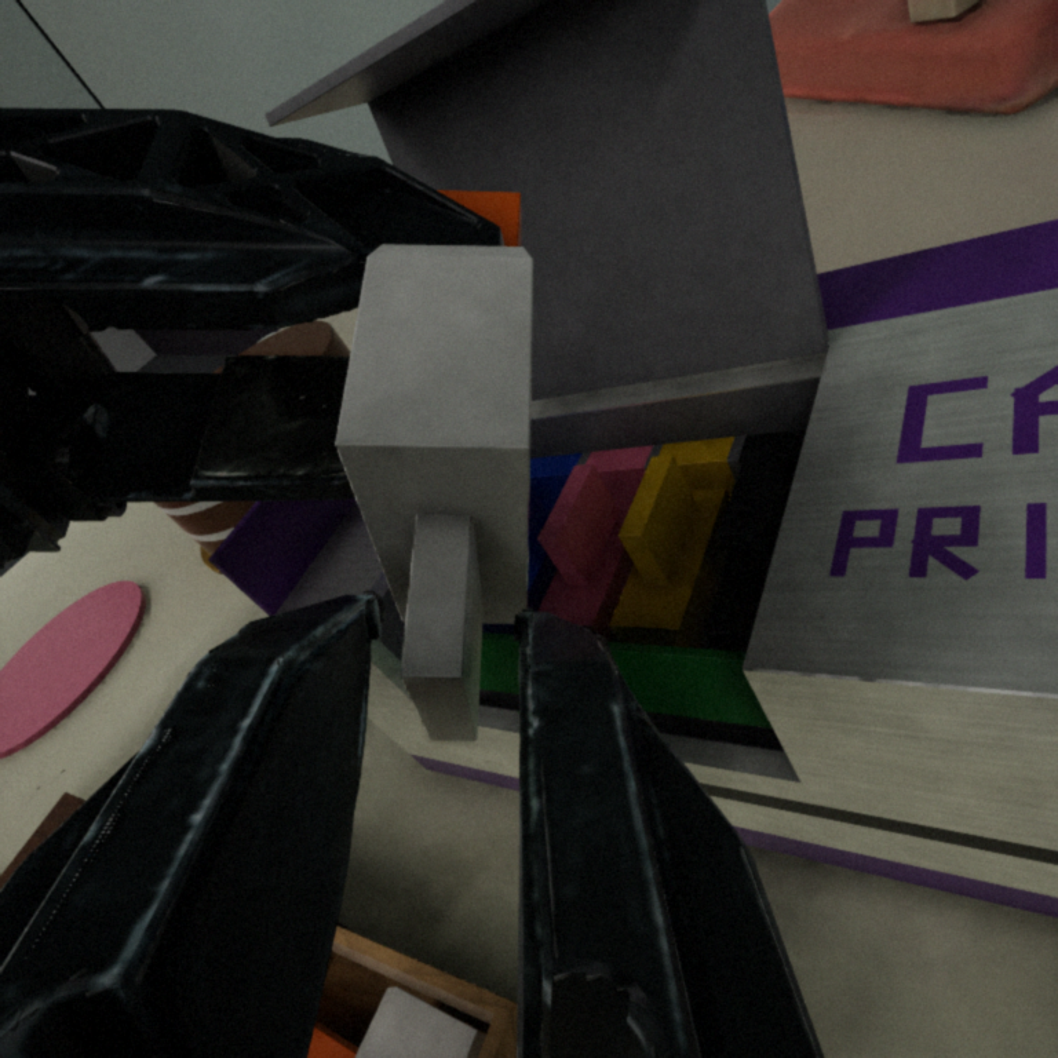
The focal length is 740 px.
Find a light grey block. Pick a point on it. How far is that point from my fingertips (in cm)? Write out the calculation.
Where the fingertips would meet: pixel (451, 620), depth ≈ 8.7 cm
Light grey block: pixel (426, 493), depth ≈ 7.5 cm
Ahead = object depth - fingertip depth = 7.5 - 8.7 = -1.2 cm
Right of the fingertips ≈ -0.1 cm
Down from the fingertips ≈ -1.4 cm
Distance = sqrt(ahead^2 + right^2 + down^2) = sqrt((-1.2)^2 + (-0.1)^2 + (-1.4)^2) = 1.8 cm
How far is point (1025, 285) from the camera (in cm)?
15.0
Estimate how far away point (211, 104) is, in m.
1.61
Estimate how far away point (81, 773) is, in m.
0.35
